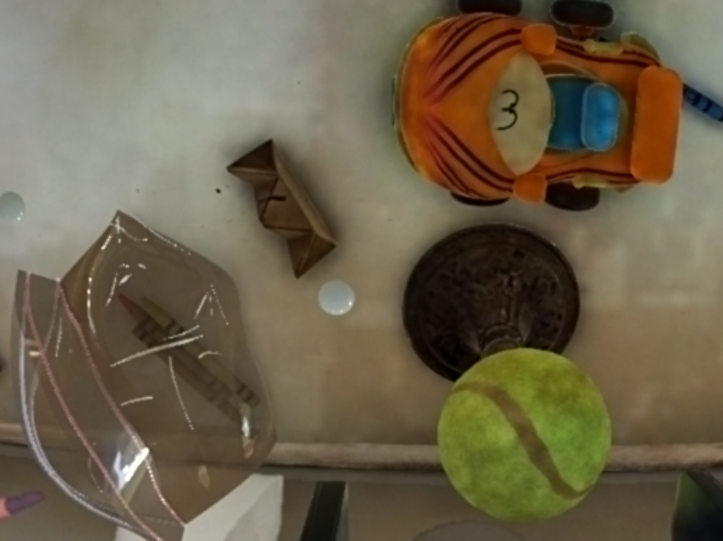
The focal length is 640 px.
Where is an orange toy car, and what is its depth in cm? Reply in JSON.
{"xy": [487, 74], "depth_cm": 22.9}
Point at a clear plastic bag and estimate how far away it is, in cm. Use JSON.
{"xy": [192, 417], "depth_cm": 29.1}
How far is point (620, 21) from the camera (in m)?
0.269
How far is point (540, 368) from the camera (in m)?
0.216
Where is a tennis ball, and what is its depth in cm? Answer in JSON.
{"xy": [506, 418], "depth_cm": 20.6}
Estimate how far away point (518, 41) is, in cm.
22.5
